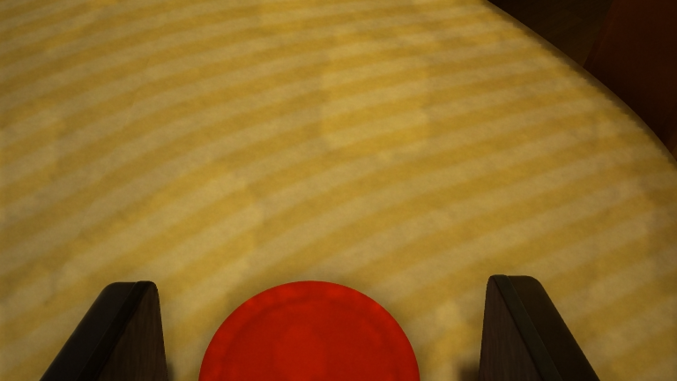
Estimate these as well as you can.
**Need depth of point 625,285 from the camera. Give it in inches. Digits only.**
4.5

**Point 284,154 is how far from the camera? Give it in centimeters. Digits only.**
12.8

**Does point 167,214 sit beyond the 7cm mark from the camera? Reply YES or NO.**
YES

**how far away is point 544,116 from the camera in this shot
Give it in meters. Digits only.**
0.138

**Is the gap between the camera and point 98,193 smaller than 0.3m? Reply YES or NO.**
YES

